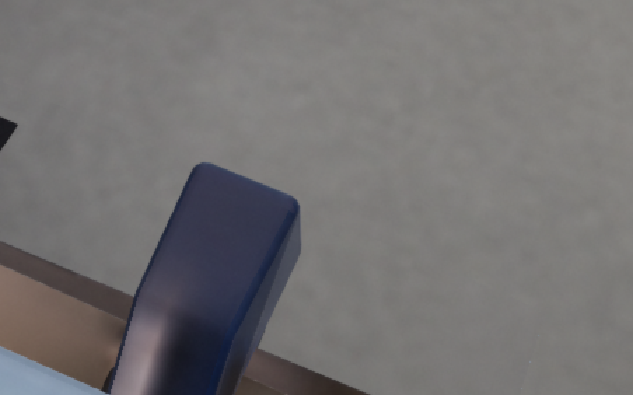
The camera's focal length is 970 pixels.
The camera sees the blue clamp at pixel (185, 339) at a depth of 135mm.
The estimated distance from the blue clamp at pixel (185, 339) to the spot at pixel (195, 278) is 9mm.
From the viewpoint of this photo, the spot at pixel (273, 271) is 144mm away.
